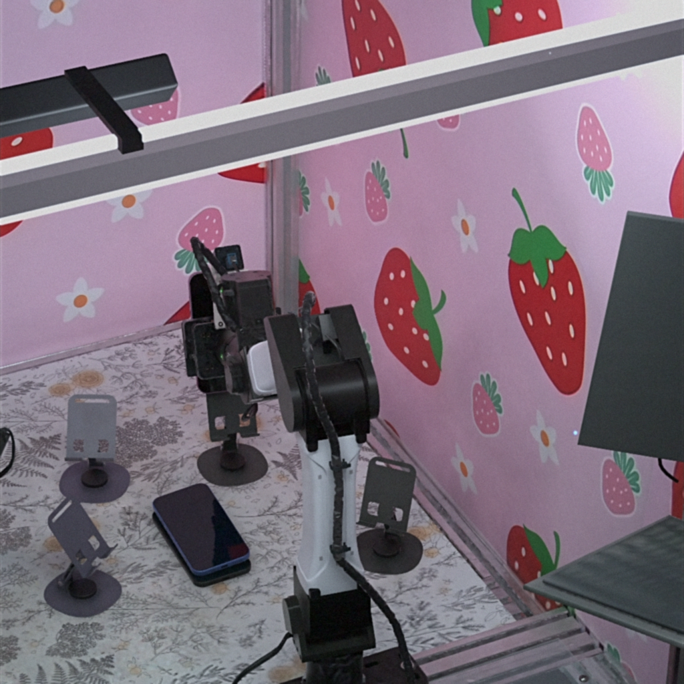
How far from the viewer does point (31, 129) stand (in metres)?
2.202

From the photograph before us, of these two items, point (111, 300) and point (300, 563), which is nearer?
point (300, 563)

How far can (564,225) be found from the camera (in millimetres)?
2837

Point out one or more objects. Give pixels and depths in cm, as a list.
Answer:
- grey phone stand (86, 586): 309.1 cm
- dark flat panel (657, 557): 253.0 cm
- black smartphone (219, 576): 310.6 cm
- dark phone stand (240, 471): 328.2 cm
- blue phone (202, 520): 317.1 cm

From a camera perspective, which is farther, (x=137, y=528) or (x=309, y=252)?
(x=309, y=252)

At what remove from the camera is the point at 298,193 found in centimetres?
352.6

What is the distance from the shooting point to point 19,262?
342.8 cm

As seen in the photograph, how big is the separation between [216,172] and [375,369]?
33.1 cm

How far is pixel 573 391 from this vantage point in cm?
291.5

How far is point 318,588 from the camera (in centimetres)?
282.3

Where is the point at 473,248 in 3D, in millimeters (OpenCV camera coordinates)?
(148, -105, 3055)

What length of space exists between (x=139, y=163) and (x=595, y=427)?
0.615m

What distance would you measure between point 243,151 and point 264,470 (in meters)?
1.172

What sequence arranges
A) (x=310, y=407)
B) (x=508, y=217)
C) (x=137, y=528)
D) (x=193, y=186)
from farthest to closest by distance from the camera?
(x=193, y=186) → (x=137, y=528) → (x=508, y=217) → (x=310, y=407)

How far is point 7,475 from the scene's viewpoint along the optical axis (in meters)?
3.275

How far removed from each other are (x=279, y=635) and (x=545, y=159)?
0.623 m

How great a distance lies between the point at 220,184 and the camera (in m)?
3.505

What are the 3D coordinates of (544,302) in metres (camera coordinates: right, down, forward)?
(0.218, -0.043, 2.925)
